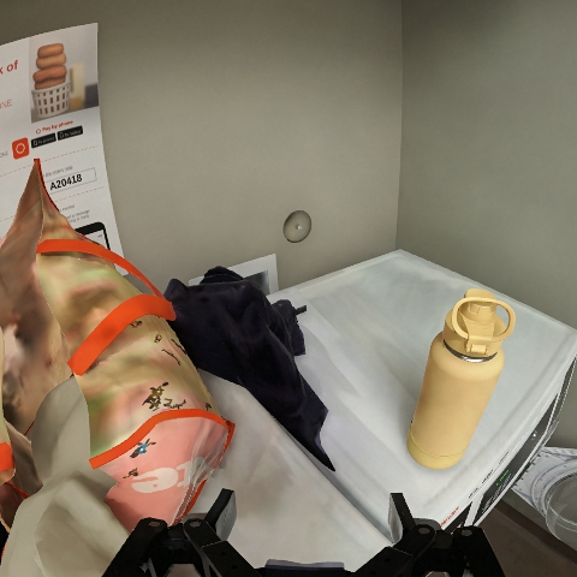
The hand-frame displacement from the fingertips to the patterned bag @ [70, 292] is 34.4 centimetres to the left, 13.7 centimetres up and 17.4 centimetres forward.
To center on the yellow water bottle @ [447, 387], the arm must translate right.
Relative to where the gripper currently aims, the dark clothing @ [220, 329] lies 17.4 centimetres to the left and 9.0 centimetres up.
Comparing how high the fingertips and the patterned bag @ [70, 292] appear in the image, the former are lower.
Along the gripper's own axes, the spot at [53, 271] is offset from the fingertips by 37.9 centimetres to the left, 16.7 centimetres up and 16.8 centimetres forward.
